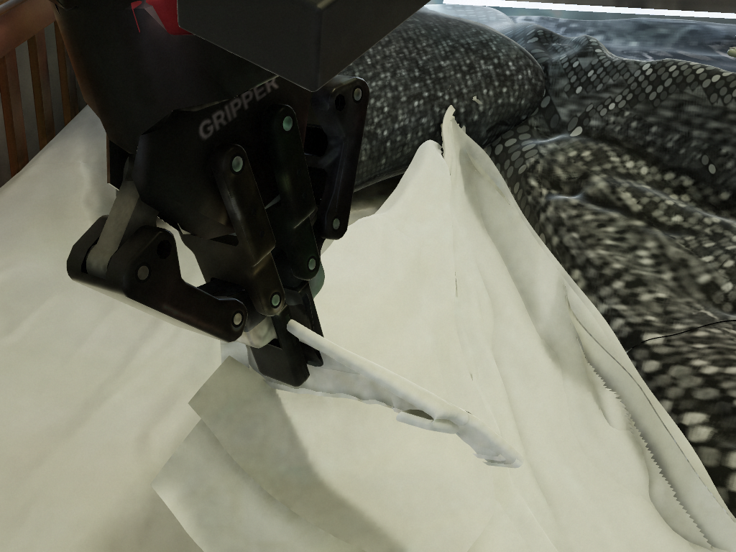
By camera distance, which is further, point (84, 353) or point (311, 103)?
point (84, 353)

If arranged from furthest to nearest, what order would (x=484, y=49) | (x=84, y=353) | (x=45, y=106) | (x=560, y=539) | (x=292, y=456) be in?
(x=45, y=106) → (x=484, y=49) → (x=84, y=353) → (x=560, y=539) → (x=292, y=456)

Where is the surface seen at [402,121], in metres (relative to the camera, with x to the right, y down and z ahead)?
(0.034, -0.153, 0.985)

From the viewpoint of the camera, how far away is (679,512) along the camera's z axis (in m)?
0.517

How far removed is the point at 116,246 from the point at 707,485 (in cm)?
37.3

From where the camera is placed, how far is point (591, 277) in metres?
0.787

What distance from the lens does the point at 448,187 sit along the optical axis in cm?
82.3

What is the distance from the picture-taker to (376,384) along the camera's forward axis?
0.372 meters

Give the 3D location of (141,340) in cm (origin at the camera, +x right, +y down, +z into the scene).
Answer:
(-17.2, 4.9, 75.8)

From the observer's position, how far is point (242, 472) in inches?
15.99

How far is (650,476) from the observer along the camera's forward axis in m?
0.548

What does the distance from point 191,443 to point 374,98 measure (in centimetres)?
63.3

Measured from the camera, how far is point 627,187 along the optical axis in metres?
0.856

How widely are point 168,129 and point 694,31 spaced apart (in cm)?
158.0

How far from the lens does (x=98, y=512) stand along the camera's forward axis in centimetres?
58.7

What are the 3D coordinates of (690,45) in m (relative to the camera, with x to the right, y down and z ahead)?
(0.524, -0.375, 1.625)

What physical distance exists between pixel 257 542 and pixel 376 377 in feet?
0.329

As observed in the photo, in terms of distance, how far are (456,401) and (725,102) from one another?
0.441 meters

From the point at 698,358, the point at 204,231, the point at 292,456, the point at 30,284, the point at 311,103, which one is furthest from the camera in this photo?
the point at 30,284

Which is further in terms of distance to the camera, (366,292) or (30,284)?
(30,284)

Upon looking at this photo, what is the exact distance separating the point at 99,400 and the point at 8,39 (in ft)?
1.987

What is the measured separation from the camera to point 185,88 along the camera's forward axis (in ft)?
0.904

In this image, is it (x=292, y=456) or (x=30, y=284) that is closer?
(x=292, y=456)
